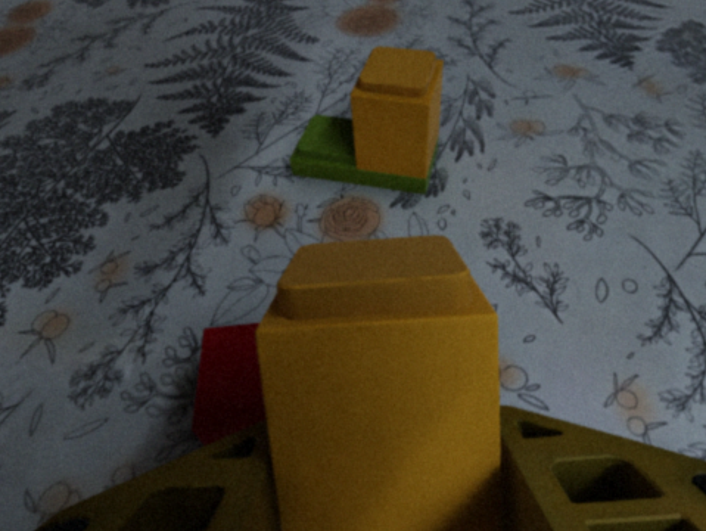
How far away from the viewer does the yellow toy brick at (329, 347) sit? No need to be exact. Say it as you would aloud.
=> Seven centimetres.
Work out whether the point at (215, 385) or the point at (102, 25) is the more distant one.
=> The point at (102, 25).
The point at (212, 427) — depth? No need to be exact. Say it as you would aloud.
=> Fourteen centimetres.
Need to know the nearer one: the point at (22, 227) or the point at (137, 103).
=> The point at (22, 227).
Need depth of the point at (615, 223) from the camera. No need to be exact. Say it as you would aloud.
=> Twenty-two centimetres.
